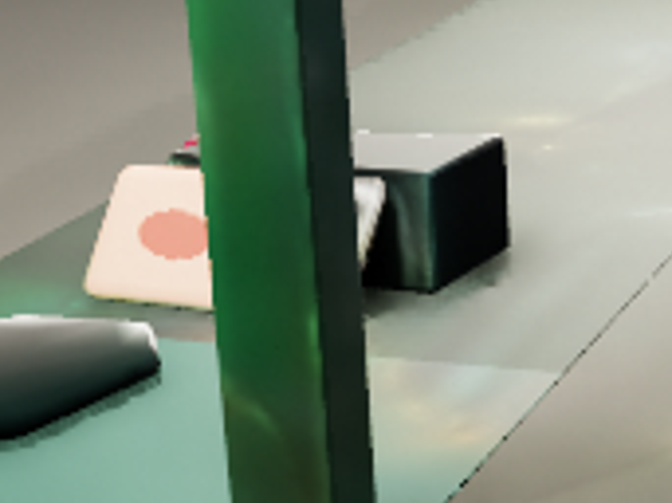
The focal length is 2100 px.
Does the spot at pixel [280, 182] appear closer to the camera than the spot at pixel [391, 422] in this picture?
Yes
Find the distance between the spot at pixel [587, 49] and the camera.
1.8 metres
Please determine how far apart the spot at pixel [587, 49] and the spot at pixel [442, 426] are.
0.9 metres
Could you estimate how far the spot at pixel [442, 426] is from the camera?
1.0 metres
